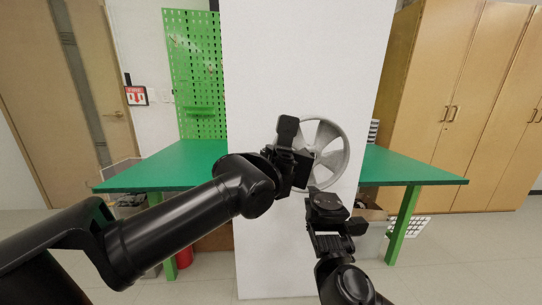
Prompt: How far off is the spot at <441, 301> from whoever took this picture? Tell me briefly.
Response: In this image, the depth of the spot at <441, 301> is roughly 41.5in.

Prompt: Measure the straight-line distance from the spot at <297, 171> to the spot at <190, 229>. Tell me briefly.
Response: Going straight from the spot at <297, 171> to the spot at <190, 229> covers 10.2in.

Prompt: What's the z-distance of the gray scraps at <126, 200> from the camera? Tell me briefly.
Response: The camera sees the gray scraps at <126, 200> at a depth of 37.2in.

Prompt: camera to the spot at <394, 260> longer than camera to the spot at <190, 229>? Write 1 for yes and 0 for no.
Response: 1

